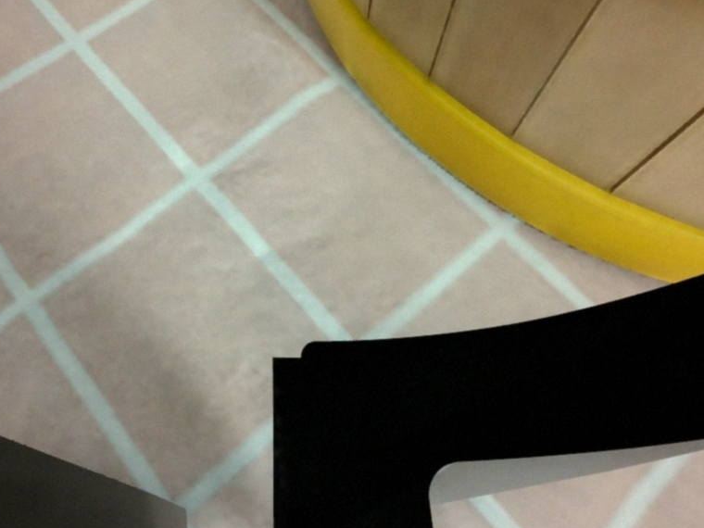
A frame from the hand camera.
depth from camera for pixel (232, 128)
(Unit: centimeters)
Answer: 10.3 centimeters
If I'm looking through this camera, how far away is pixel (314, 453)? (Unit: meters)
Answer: 0.035 meters
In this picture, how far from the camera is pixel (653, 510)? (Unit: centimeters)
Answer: 8.5 centimeters
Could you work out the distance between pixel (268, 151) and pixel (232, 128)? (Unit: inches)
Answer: 0.4 inches
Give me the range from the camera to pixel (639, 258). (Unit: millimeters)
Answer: 94 millimeters
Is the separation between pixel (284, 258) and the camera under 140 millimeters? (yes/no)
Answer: Yes
